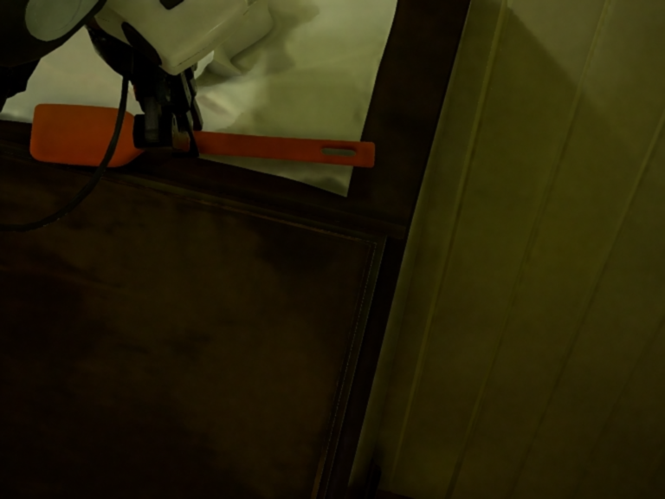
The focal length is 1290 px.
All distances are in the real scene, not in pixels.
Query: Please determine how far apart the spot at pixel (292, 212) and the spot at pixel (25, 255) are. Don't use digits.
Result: twenty-one centimetres
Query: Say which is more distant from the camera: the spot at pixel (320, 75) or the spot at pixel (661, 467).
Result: the spot at pixel (661, 467)
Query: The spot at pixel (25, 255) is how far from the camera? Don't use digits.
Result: one hundred centimetres
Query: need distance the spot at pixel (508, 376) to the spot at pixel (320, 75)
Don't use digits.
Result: seventy-one centimetres
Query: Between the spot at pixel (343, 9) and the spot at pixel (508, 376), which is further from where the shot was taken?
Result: the spot at pixel (508, 376)
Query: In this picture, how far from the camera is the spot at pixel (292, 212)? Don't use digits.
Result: ninety-eight centimetres
